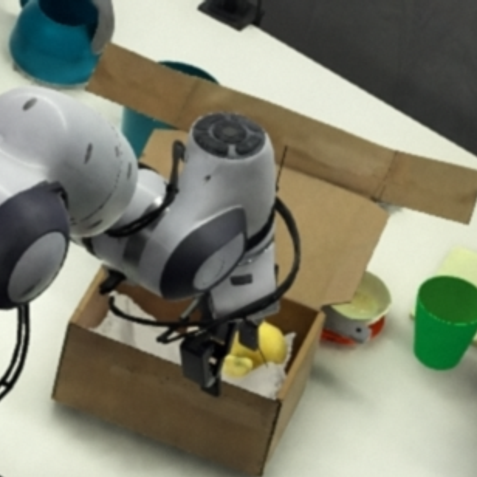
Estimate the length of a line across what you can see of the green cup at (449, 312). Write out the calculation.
Actual size ≈ 10.1 cm
Edge pixels: (447, 369), (451, 276)
Size in the image = √((451 − 447)² + (369 − 276)²) = 93 px
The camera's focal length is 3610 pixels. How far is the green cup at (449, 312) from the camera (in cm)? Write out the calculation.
Distance from the camera = focal length × actual size ÷ size in the image = 3610 × 10.1 ÷ 93 = 392.1 cm
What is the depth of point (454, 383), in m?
3.885
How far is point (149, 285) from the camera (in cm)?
333.3
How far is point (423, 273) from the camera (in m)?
4.003
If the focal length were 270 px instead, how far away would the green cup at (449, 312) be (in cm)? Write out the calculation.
Distance from the camera = focal length × actual size ÷ size in the image = 270 × 10.1 ÷ 93 = 29.3 cm
